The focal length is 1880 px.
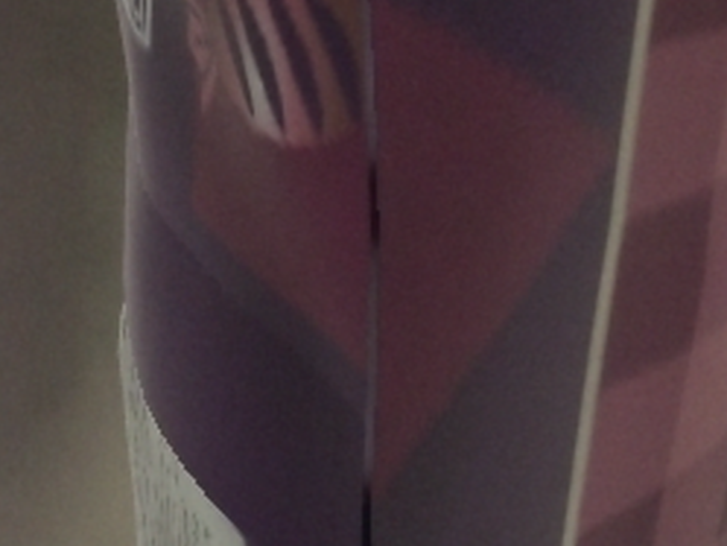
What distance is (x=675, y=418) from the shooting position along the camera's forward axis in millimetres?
66

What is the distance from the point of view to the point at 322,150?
0.286ft

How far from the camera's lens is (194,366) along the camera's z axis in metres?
0.10

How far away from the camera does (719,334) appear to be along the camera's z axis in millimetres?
66

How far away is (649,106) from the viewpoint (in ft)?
0.18

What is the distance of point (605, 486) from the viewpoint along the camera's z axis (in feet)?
0.21

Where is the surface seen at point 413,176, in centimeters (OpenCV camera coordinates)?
(0.1, -0.2, 4.7)

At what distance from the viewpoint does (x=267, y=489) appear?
10.0 centimetres

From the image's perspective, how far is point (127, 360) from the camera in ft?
0.49

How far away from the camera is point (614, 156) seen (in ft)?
0.18
